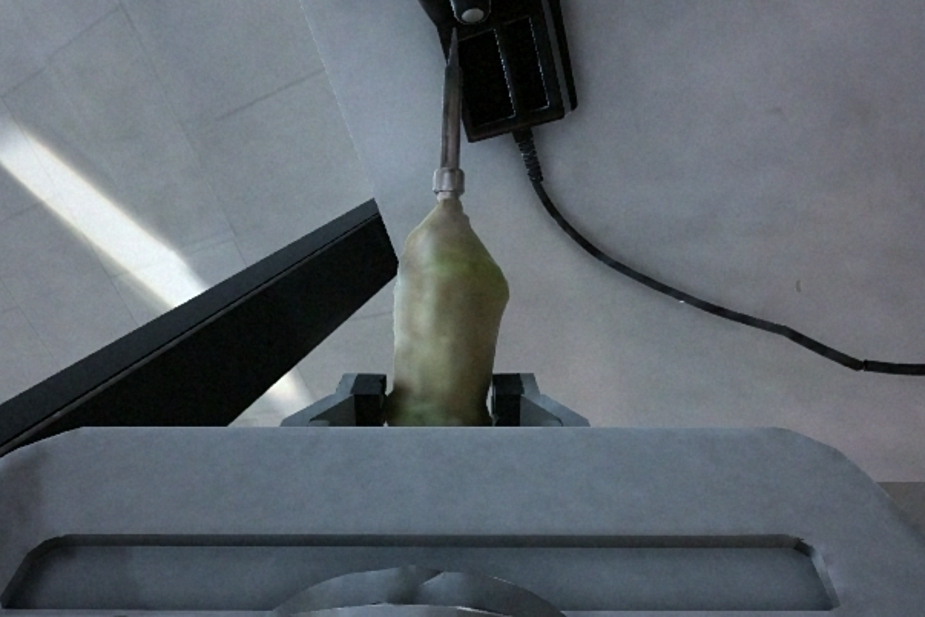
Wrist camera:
- Test item: indicate whether the black cord @ (x=904, y=369) is located left or right of the gripper.
- right
- Would the gripper still be short of the black cord @ (x=904, y=369) after advancing 0.07 m in the direction it points? Return a boolean.
- false
